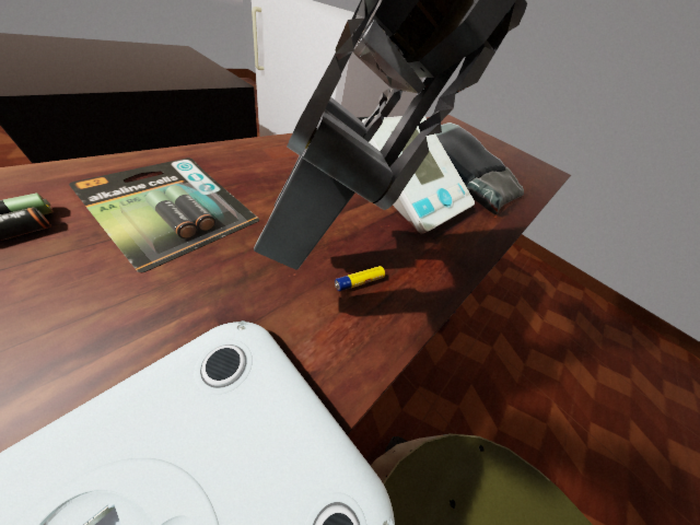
1. What's the depth to point (68, 401) in millimeters?
109 millimetres.
2. Estimate how far from the lens point (230, 335) is. (in millimeters)
129 millimetres.
3. How far off is the yellow battery at pixel (360, 278) from whoever took this picture in millimeters?
183 millimetres.
4. What is the depth value of point (207, 69) in millimeters?
809 millimetres.
5. Camera-to-point (420, 10) range in millimeters?
63 millimetres.
